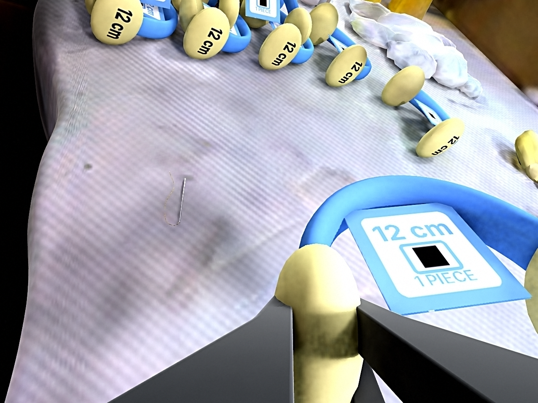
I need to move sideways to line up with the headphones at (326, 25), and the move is 0.059 meters right.
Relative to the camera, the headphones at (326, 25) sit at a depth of 0.468 meters.
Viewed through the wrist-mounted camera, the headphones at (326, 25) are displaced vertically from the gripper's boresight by 0.131 meters up.
